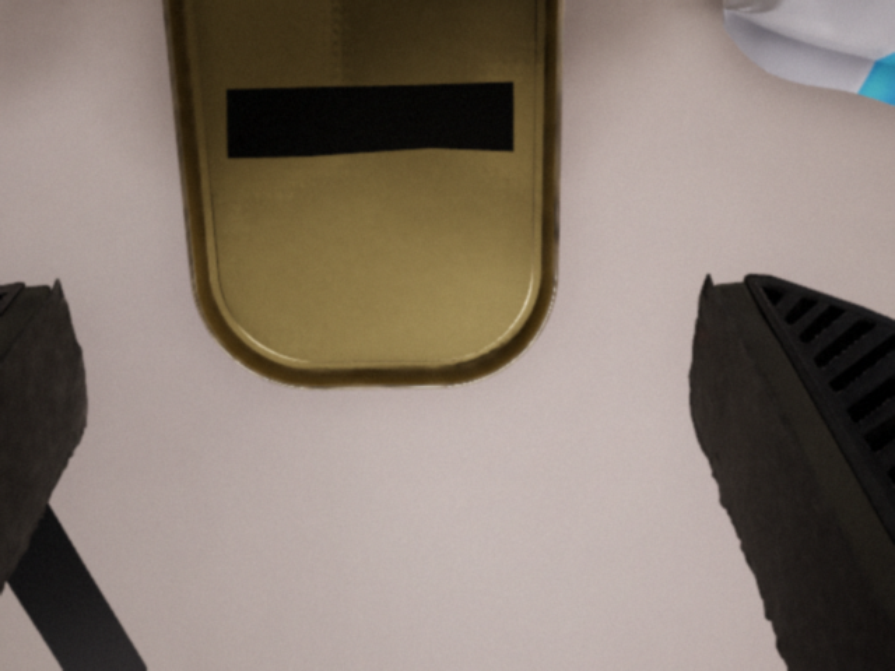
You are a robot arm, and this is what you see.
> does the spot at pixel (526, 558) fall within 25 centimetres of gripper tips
Yes
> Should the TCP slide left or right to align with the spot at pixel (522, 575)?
Going by the photo, right.
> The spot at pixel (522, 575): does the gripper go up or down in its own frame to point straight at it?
In the tool frame, the vertical direction toward the spot at pixel (522, 575) is down.
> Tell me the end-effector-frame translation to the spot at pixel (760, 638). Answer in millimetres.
In the gripper frame, the offset from the fingertips to the spot at pixel (760, 638) is 83 millimetres right, 108 millimetres down and 42 millimetres forward.
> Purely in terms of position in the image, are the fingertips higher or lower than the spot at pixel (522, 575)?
In the image, the fingertips appear higher than the spot at pixel (522, 575).
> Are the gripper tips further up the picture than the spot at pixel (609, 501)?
Yes.
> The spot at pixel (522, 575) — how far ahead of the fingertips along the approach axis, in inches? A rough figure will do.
The spot at pixel (522, 575): 2 inches.
